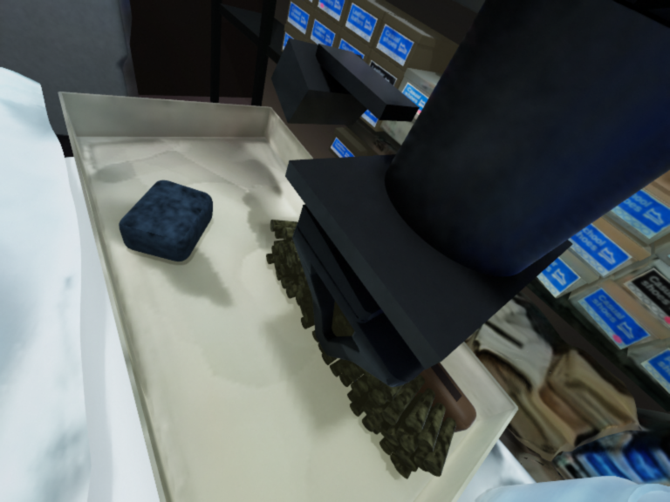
From where this photo was taken, how far away is the small dark sponge at (177,219)?
[1] 164mm
[2] 610mm
[3] 316mm
[4] 85mm
Answer:
[1] 164mm
Taking depth into account, what's the distance between point (161,376) and the shoe box at (364,27)?
[1] 742mm
[2] 1150mm
Answer:
[2] 1150mm
The shoe box at (364,27) and point (53,325): which one is nearer to the camera?
[1] the shoe box at (364,27)
[2] point (53,325)
Answer:
[2] point (53,325)
Of the two, point (167,430) and point (420,64), which is closest to the camera?
[1] point (167,430)
[2] point (420,64)
Answer:
[1] point (167,430)
Can you see whether point (161,376) or point (97,200) is farther from the camera?
[1] point (97,200)
[2] point (161,376)
Answer:
[1] point (97,200)
What is the distance between the camera and point (235,497)?
[1] 116mm
[2] 183mm
Answer:
[1] 116mm
distance from camera to point (427,96)?
[1] 426mm
[2] 219mm
[3] 829mm
Answer:
[3] 829mm
